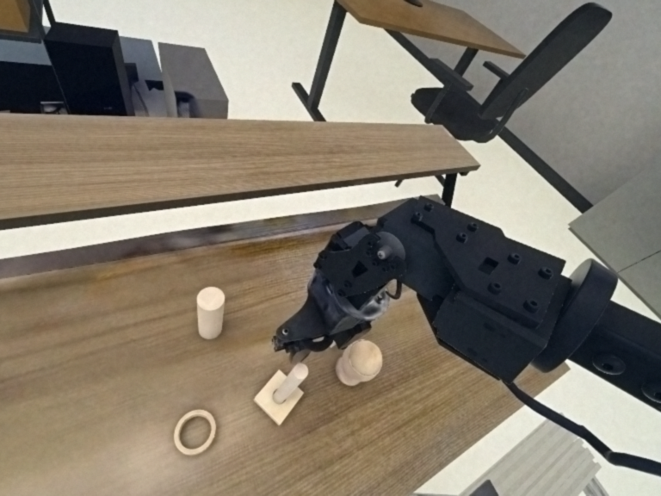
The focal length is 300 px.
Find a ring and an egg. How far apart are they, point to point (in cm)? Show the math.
Ring: at (200, 449), depth ~ 31.2 cm
Egg: at (367, 356), depth ~ 36.3 cm
Difference across the image ~ 19.8 cm
Depth difference = 36.3 - 31.2 = 5.1 cm
Distance = sqrt(difference across the image**2 + depth difference**2) = sqrt(19.8**2 + 5.1**2) = 20.4 cm
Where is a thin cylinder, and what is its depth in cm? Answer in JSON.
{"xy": [283, 390], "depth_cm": 32.6}
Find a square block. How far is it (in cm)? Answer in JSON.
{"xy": [288, 404], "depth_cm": 36.7}
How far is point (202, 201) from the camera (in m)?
0.36
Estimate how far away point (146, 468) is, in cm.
30.3
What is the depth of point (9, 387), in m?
0.31
